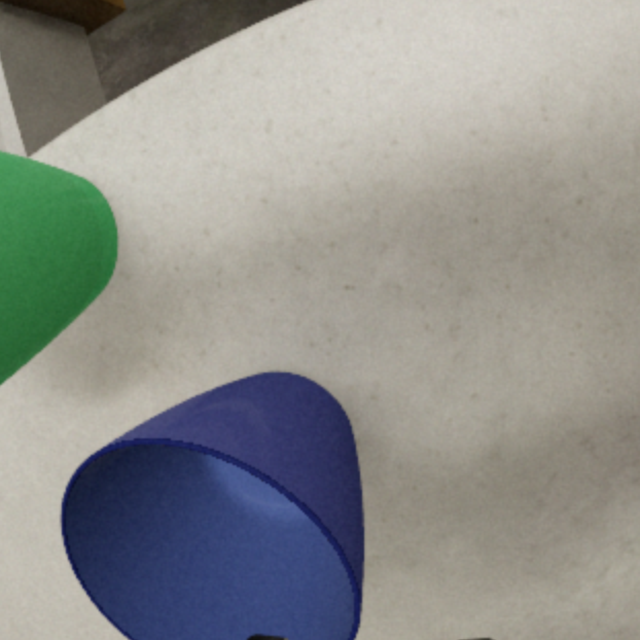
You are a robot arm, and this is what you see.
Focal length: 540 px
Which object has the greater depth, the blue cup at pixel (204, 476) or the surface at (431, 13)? blue cup at pixel (204, 476)
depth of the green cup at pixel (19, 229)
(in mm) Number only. 121
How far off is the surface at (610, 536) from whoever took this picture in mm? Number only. 173
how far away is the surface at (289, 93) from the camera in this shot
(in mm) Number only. 160
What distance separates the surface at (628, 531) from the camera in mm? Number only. 171
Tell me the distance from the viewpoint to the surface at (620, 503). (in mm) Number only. 169
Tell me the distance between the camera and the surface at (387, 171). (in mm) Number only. 160
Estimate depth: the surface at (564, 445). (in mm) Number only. 168
